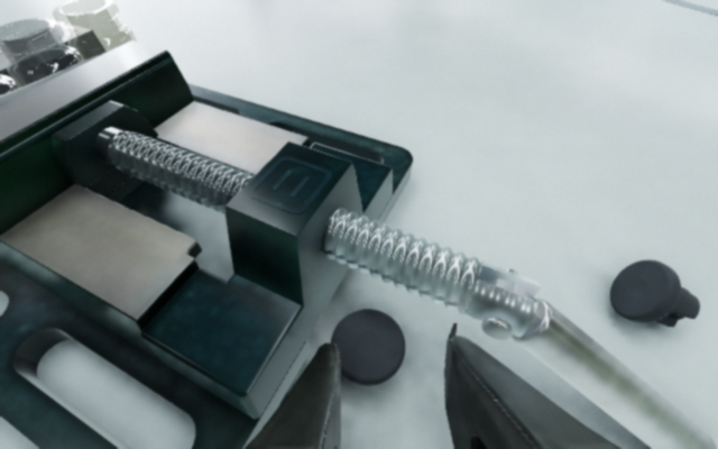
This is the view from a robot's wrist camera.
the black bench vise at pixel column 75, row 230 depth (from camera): 3.8 in.
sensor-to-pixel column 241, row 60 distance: 8.3 in.
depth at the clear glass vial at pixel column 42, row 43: 4.2 in.
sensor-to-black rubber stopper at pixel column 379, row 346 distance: 3.4 in.
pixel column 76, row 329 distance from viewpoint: 3.8 in.
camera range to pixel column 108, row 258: 3.5 in.
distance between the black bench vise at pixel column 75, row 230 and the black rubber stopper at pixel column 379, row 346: 3.5 in.
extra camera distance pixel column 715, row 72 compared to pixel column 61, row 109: 3.9 in.
